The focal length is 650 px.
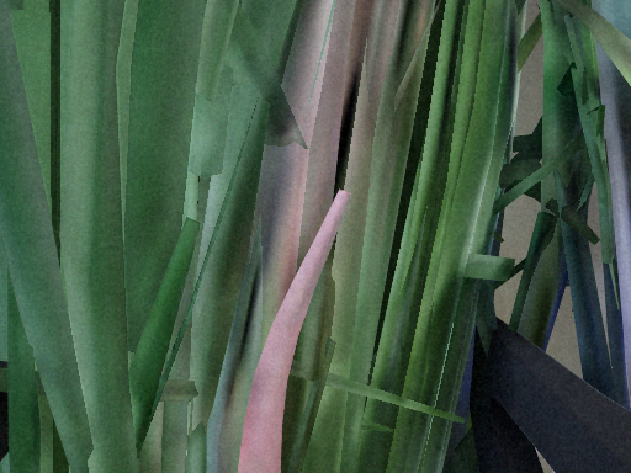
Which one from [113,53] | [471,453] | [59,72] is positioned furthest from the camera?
[471,453]

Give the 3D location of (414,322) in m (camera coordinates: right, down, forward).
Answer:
(0.015, 0.013, 0.096)

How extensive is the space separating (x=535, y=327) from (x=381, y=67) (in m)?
0.050

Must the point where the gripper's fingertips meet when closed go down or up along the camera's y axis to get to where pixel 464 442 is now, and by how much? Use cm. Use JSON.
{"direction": "down", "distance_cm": 2.0}

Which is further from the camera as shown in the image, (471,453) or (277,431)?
(471,453)

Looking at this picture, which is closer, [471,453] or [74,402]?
[74,402]

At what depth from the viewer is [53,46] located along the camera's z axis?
0.081 metres

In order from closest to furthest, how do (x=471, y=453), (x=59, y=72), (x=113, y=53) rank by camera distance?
(x=113, y=53)
(x=59, y=72)
(x=471, y=453)

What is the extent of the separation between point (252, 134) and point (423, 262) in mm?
33

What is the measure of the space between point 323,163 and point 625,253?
0.154ft

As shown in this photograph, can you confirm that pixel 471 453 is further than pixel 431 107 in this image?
Yes

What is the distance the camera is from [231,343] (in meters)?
0.085

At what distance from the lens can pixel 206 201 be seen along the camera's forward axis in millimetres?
80

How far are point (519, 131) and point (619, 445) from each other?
6.5cm

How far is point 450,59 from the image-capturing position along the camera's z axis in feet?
0.280

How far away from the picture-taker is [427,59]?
0.089 m

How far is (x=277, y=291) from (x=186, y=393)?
19mm

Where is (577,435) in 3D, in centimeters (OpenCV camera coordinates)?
(3.1, 2.3, 7.7)

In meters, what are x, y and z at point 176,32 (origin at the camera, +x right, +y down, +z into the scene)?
(-0.014, -0.020, 0.065)

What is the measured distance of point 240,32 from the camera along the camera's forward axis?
69 mm

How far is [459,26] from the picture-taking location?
0.084m

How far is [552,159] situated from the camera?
0.300 feet

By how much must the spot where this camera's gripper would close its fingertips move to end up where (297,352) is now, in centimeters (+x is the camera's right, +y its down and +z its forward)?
(0.4, -0.3, -3.0)

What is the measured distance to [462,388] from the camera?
0.385 ft

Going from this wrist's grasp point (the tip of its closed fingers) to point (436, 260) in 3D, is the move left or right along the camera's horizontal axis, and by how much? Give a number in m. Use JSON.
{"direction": "right", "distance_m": 0.023}

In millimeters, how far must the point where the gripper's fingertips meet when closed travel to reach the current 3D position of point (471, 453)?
40

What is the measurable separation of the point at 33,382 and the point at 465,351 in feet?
0.215
